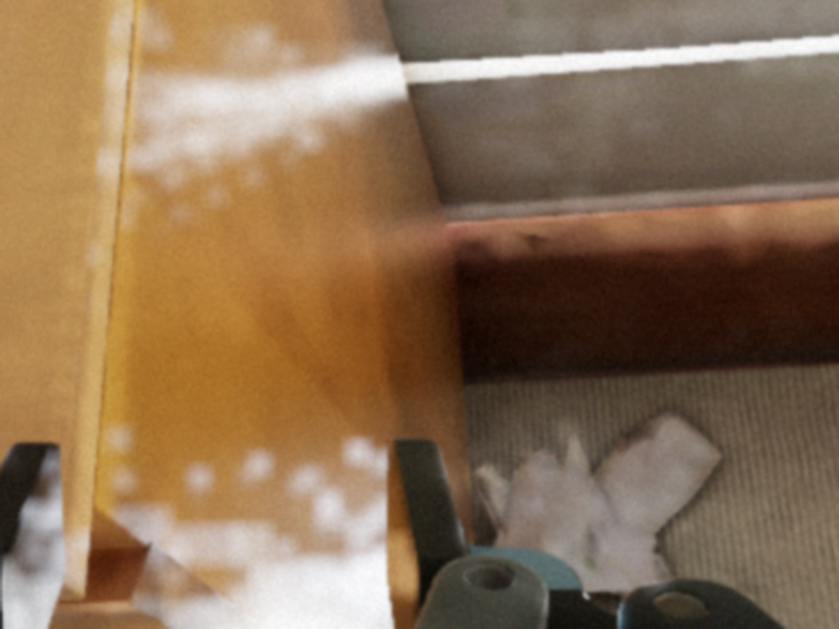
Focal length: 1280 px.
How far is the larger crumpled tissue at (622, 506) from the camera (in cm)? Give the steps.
Actual size ~ 16.8 cm
Edge pixels: (493, 541), (700, 486)
Size in pixels = sqrt((700 - 493)**2 + (541 - 486)**2) = 214 px
Distance = focal length * actual size / size in pixels = 1280 * 16.8 / 214 = 100.5 cm
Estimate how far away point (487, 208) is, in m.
1.160
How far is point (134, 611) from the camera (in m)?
0.283
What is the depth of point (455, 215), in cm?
117.0
